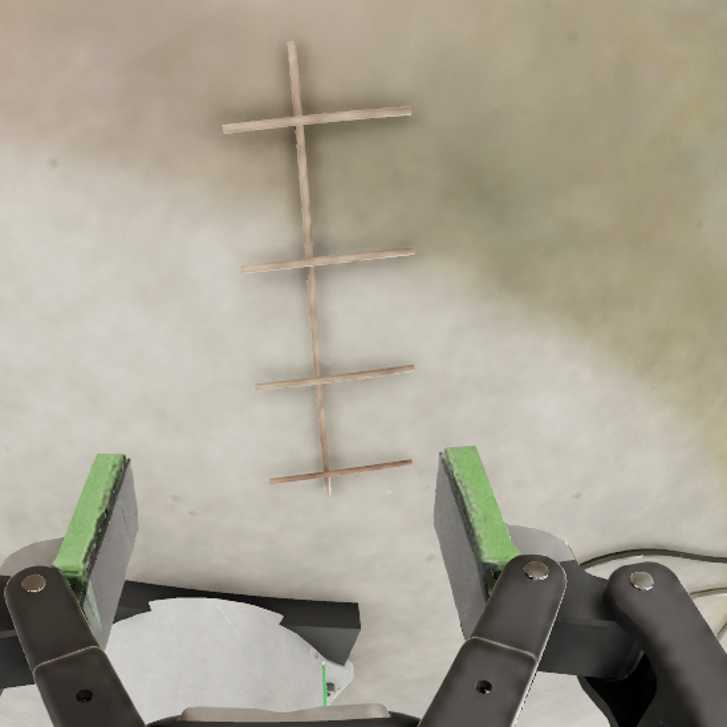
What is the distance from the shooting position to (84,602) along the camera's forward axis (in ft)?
0.346

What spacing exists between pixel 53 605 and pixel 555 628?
0.279ft

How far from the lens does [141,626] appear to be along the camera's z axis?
346 millimetres

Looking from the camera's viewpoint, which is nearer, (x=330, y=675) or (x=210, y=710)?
(x=210, y=710)

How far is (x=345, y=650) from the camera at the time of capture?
0.389m

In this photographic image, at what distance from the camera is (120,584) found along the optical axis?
13.3cm

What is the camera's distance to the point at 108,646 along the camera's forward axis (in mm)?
349

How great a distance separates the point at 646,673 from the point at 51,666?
0.101 meters

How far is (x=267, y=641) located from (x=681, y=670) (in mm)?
305

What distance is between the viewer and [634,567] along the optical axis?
0.110 m

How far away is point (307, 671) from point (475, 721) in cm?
32.1

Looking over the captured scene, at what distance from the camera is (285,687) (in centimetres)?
34.6

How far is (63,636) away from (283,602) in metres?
0.303

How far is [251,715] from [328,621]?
0.305 meters

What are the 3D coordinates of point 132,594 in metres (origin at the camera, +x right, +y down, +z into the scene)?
(-0.130, 0.137, 0.355)

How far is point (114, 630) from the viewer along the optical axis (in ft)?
1.158

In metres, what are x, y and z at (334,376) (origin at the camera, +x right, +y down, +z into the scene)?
(-0.012, 0.005, 0.288)

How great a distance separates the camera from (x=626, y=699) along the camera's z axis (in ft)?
0.356

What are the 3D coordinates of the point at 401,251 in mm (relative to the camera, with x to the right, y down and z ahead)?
(15, -44, 258)
